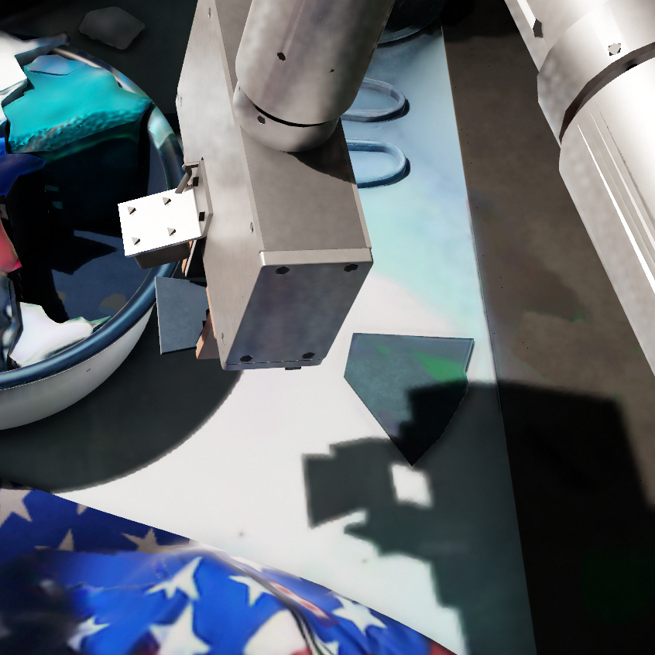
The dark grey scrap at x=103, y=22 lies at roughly 959 mm from the camera.
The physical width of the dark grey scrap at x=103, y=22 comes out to 41 mm.
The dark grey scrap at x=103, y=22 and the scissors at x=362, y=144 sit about 209 mm from each other.
